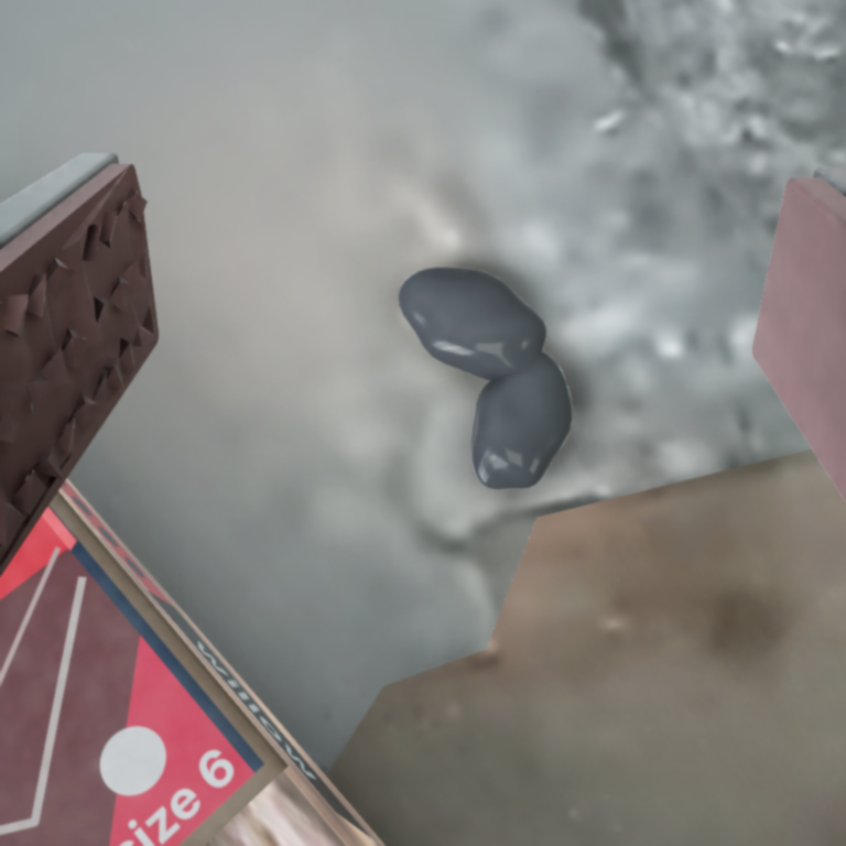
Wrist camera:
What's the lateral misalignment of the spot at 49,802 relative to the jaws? 11.1 cm to the left
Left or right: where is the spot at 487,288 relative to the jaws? right
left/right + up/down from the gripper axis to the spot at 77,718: 10.6 cm to the left and 17.2 cm down
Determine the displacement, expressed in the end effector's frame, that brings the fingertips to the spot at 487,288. 1.2 cm to the right, 9.3 cm down and 23.1 cm forward
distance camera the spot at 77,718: 26.5 cm
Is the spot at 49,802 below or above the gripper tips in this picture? below
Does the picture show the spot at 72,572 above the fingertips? no
